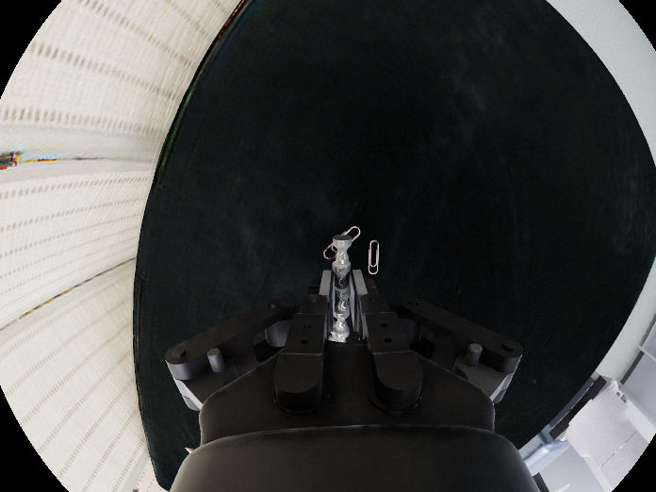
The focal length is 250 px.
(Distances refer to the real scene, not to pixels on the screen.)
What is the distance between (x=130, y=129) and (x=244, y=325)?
352 mm

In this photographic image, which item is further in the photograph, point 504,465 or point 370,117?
point 370,117

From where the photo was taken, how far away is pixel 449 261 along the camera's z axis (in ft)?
0.627

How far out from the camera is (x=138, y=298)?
0.214 meters

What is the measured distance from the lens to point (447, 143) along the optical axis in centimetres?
16.6

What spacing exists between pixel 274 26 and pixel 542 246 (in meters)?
0.306

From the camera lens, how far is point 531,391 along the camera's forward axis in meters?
0.242

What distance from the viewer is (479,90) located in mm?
151

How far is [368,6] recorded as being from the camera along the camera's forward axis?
136 millimetres

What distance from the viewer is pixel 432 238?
0.186 metres

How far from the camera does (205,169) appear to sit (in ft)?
0.582

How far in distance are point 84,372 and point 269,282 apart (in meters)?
0.679

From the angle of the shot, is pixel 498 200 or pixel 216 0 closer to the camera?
pixel 498 200

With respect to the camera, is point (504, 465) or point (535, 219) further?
point (535, 219)

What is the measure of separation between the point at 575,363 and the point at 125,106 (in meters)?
0.754

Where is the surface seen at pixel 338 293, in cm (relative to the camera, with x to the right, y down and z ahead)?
(0.6, 2.8, 15.0)

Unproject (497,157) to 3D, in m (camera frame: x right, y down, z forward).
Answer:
(0.136, -0.071, 0.165)
